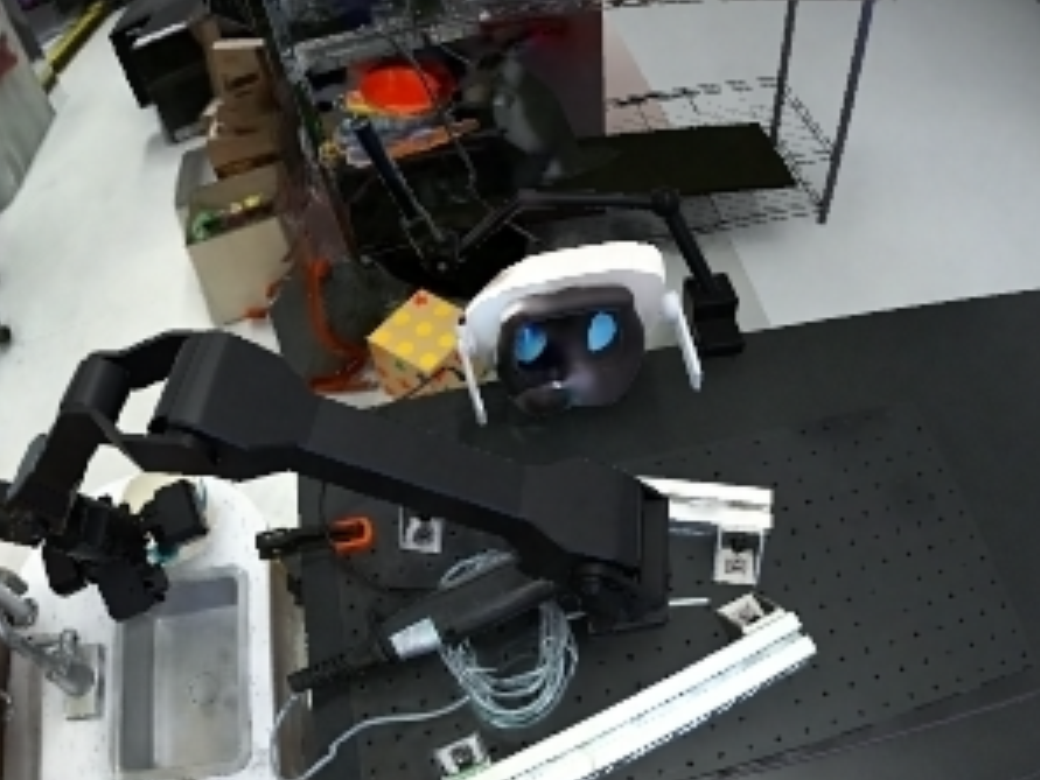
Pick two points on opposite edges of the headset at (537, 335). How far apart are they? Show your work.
True span ≈ 19.4 cm
Edge pixels: (459, 351), (682, 308)
Apparent span = √((682 - 459)² + (351 - 308)²) = 227 px
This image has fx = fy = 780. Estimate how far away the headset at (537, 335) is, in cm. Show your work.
Depth = focal length · true span / apparent span = 780 · 19.4 / 227 = 66.7 cm
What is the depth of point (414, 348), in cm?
154.1
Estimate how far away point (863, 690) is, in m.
0.603
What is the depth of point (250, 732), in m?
0.775
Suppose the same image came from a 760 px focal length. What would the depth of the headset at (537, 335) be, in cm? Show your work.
Depth = focal length · true span / apparent span = 760 · 19.4 / 227 = 65.0 cm
